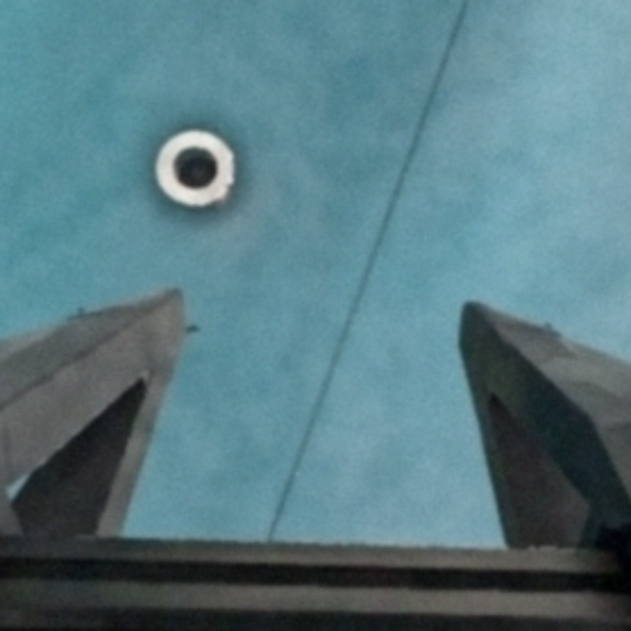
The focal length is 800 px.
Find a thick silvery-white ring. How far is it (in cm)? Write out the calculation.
Position in the image: (214, 198)
Endpoints: (168, 143), (226, 201)
Size in pixels = sqrt((226 - 168)^2 + (201 - 143)^2) = 82 px
Actual size: about 2.7 cm
Distance = focal length * actual size / size in pixels = 800 * 2.7 / 82 = 26.3 cm
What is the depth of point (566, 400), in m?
0.10
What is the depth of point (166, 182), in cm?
26.3
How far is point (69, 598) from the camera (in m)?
0.08
